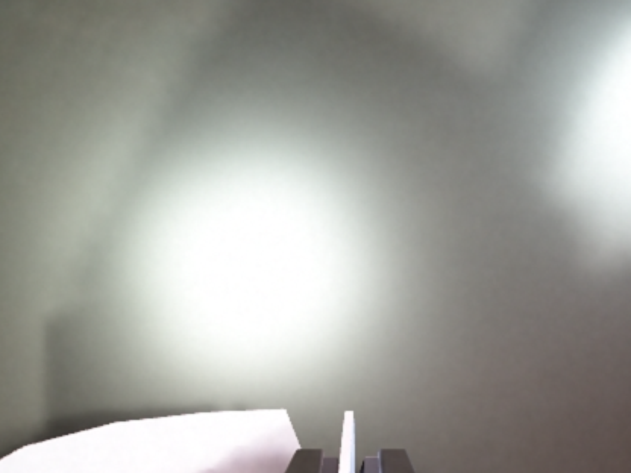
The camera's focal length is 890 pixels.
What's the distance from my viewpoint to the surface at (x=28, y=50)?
It's 19.0 centimeters away.
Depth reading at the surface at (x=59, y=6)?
Around 18.9 centimeters.
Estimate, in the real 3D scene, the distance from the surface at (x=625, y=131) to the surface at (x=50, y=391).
The distance is about 13.3 centimeters.
